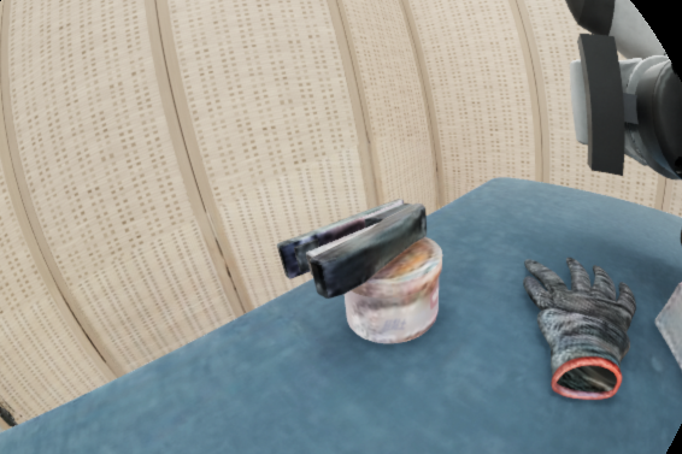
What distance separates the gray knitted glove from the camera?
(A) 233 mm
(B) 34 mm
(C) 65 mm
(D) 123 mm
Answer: D
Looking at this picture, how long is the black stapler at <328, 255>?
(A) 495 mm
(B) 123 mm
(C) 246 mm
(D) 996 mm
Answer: B
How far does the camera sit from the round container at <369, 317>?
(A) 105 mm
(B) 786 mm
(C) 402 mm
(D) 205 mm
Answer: D
